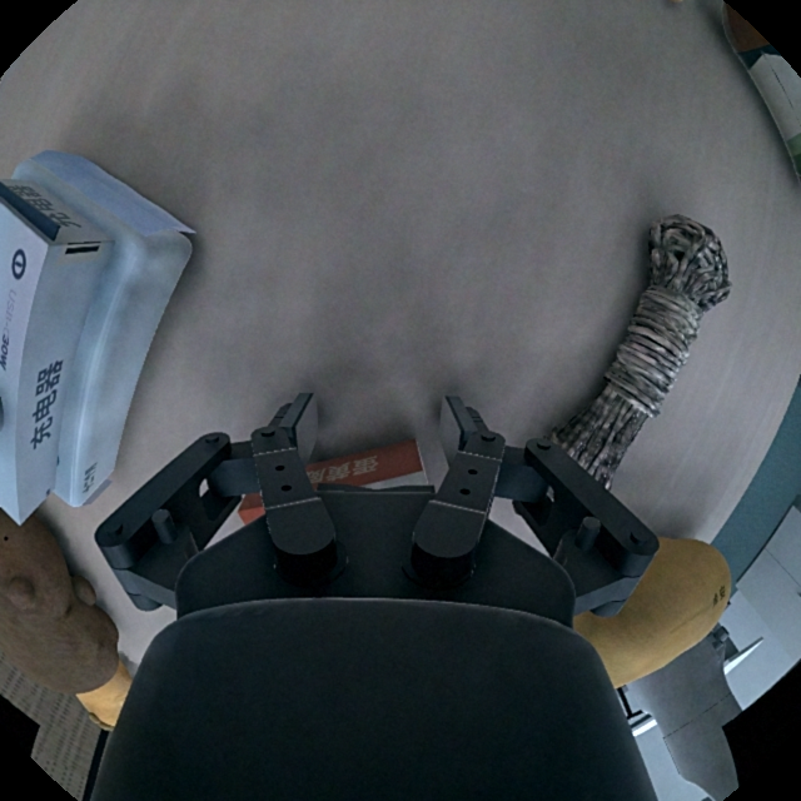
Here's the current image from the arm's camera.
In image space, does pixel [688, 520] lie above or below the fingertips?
below
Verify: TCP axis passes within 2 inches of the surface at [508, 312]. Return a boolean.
false
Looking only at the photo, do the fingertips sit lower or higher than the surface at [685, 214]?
lower
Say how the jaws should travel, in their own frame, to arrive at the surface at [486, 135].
right: 1.8 inches; up: 4.9 inches; forward: 0.2 inches
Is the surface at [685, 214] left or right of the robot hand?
right
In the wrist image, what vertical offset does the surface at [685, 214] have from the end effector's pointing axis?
up: 4.3 inches
